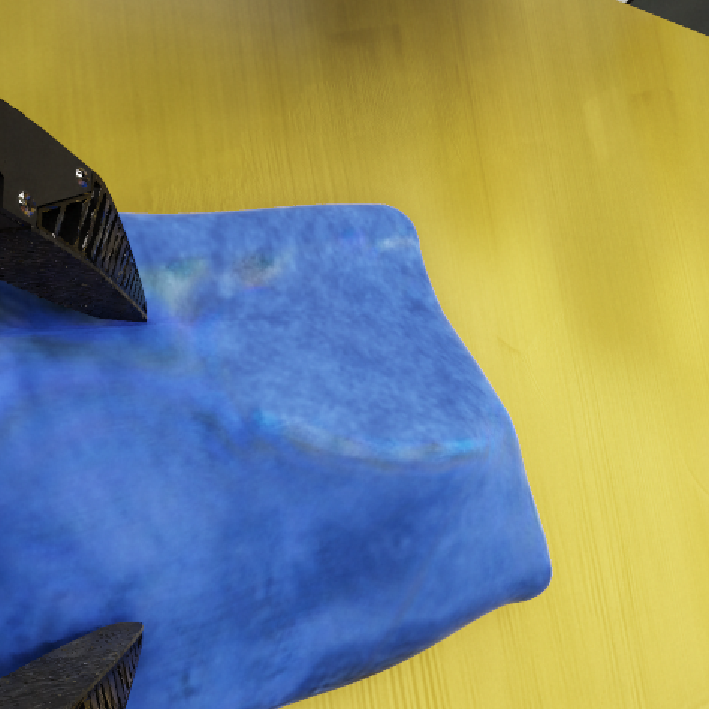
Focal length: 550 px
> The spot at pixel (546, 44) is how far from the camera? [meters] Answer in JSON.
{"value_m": 0.373}
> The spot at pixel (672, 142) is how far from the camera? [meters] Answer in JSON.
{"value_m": 0.429}
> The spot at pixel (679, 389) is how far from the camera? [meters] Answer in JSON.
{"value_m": 0.379}
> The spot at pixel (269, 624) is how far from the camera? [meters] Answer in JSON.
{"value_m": 0.197}
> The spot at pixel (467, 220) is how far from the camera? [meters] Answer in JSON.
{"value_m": 0.310}
